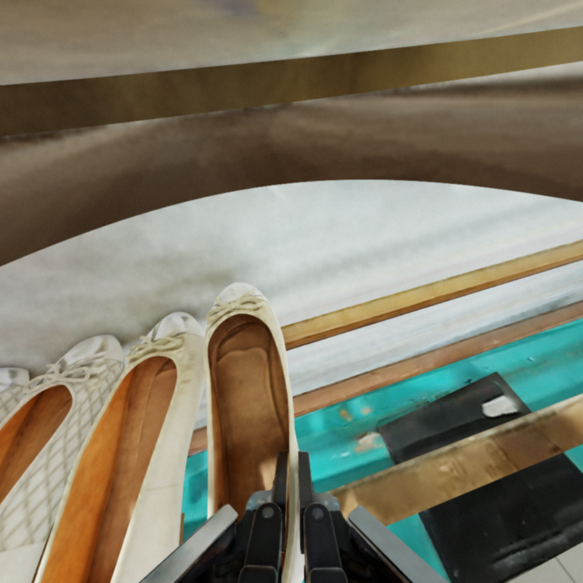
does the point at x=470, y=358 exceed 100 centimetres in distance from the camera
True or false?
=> False
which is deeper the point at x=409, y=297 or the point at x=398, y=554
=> point at x=409, y=297
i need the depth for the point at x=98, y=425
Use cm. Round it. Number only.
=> 18
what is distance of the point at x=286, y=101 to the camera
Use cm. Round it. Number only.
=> 13
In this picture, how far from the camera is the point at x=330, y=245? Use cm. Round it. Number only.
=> 29
